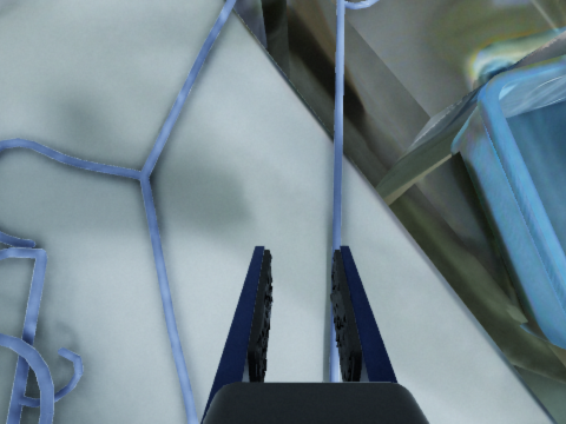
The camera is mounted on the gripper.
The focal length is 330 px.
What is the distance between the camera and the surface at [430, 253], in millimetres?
350 millimetres
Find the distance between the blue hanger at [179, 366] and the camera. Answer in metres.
0.186 metres
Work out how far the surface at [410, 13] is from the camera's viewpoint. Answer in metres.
0.255 metres
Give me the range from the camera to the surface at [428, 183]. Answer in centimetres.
28.7 centimetres
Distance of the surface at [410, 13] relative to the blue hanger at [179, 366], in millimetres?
293 millimetres
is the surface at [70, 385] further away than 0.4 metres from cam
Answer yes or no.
no
